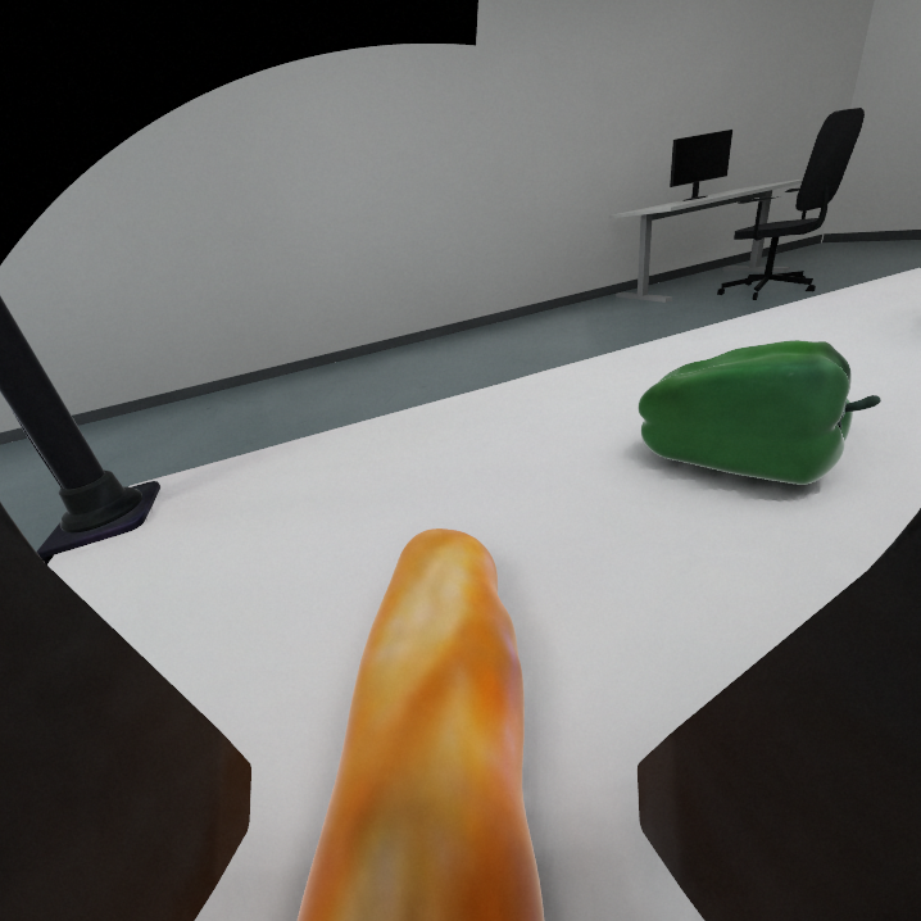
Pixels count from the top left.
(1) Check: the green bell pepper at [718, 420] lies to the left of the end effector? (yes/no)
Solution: no
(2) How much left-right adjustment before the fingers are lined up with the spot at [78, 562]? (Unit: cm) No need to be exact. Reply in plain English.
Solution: The TCP must translate sideways to align with the spot at [78, 562], by 23 centimeters to the left.
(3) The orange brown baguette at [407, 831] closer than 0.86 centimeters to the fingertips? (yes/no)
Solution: no
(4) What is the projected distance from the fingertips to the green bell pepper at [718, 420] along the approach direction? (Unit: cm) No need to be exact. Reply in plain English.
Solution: Counting only the direction the gripper points, the green bell pepper at [718, 420] is ahead of the jaw tips by 13 centimeters.
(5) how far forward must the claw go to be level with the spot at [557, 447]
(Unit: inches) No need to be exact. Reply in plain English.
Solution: Along the tool axis, the spot at [557, 447] sits beyond the tool tip by 9 inches.
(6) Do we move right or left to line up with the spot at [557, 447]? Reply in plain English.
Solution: Relative to my fingers, the spot at [557, 447] is on my right.
